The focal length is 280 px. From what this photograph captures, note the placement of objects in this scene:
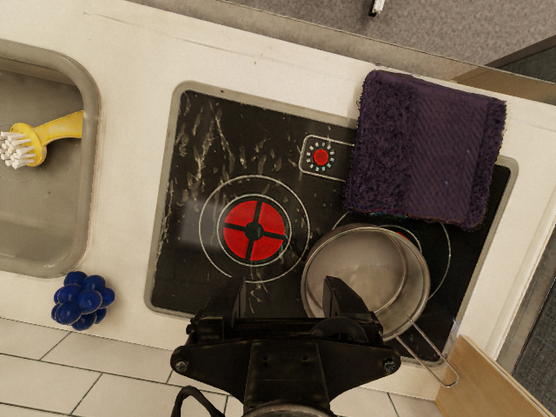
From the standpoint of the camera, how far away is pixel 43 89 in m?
0.279

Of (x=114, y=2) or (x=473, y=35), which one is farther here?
(x=473, y=35)

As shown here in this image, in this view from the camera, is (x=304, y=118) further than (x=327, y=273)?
No

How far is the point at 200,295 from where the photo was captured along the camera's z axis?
0.247 metres

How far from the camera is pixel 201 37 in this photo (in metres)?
0.212

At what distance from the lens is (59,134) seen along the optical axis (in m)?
0.275

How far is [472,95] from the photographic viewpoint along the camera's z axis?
215 millimetres

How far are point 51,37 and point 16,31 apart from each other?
0.026m

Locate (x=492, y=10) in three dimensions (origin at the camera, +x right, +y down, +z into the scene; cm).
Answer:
(59.0, -54.4, 78.5)

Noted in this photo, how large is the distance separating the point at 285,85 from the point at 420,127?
104mm

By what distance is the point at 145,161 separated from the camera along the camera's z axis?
229mm

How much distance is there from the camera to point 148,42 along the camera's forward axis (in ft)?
0.695

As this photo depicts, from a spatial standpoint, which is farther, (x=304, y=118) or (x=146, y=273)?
(x=146, y=273)

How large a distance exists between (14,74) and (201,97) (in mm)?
208

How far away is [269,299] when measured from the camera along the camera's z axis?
248 millimetres

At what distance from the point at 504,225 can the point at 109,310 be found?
1.146 ft

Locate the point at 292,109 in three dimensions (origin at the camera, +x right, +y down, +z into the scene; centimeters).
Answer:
(1.1, -7.6, 21.7)
